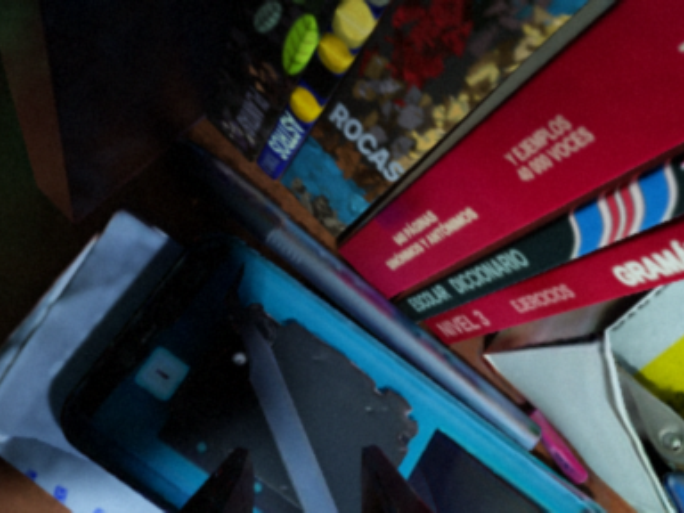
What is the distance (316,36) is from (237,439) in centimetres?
11.4

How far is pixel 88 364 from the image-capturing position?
0.677ft

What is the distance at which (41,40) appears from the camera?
0.120 m

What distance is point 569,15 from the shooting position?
0.118m

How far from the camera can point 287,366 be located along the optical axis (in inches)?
8.61

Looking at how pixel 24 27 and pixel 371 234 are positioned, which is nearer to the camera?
pixel 24 27

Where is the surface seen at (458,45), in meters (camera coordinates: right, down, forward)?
(0.022, -0.040, 0.139)

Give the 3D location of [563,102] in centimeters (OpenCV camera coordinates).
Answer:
(3.9, -2.7, 12.9)

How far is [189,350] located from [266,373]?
0.024m

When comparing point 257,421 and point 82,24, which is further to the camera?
point 257,421

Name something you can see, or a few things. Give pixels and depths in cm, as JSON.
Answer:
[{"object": "pen", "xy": [407, 335], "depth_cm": 23.1}, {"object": "teal phone back cover", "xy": [164, 325], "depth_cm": 21.3}, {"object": "metal tweezers", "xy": [289, 449], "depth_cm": 20.9}]

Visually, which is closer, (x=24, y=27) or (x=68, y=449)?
(x=24, y=27)

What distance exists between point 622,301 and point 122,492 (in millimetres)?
145

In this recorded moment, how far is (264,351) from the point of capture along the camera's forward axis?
0.693 ft

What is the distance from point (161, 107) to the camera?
19.3 cm

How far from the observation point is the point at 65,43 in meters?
0.124

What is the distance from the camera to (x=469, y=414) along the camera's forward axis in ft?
0.755
